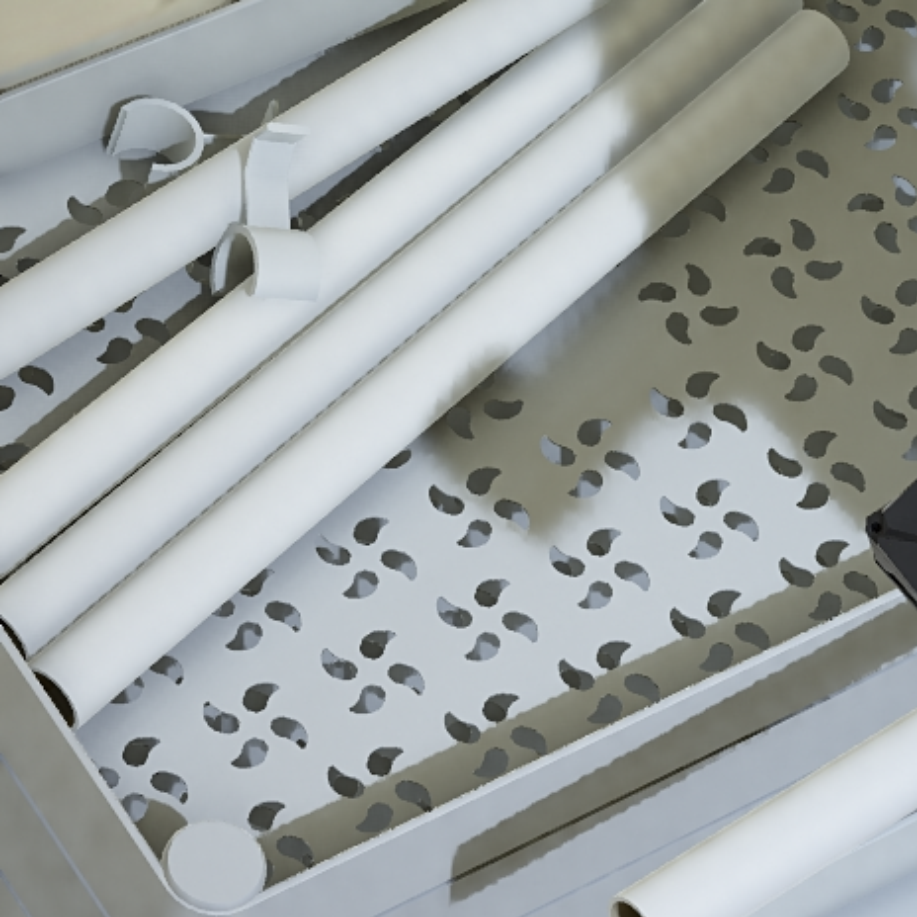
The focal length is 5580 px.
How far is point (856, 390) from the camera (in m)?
1.258
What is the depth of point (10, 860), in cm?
118.1
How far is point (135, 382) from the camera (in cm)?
120.0
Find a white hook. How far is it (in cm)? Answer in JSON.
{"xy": [242, 250], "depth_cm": 123.1}
